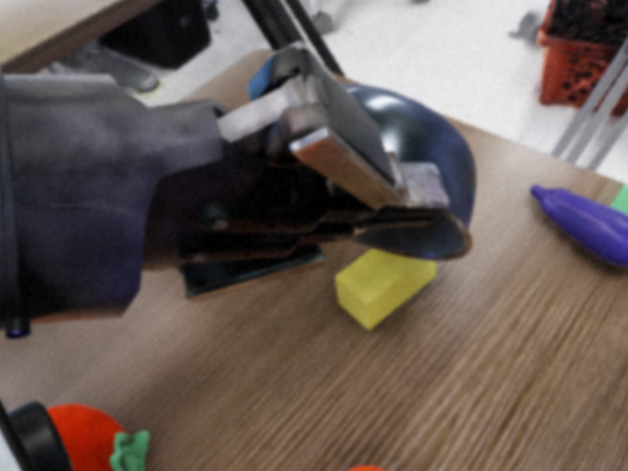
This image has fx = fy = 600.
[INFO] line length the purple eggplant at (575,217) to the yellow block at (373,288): 14.3 cm
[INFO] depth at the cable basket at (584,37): 140.1 cm
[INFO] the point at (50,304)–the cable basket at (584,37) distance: 151.4 cm
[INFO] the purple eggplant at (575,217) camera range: 37.5 cm
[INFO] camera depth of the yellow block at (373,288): 35.0 cm
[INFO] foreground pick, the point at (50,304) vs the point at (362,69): the point at (50,304)
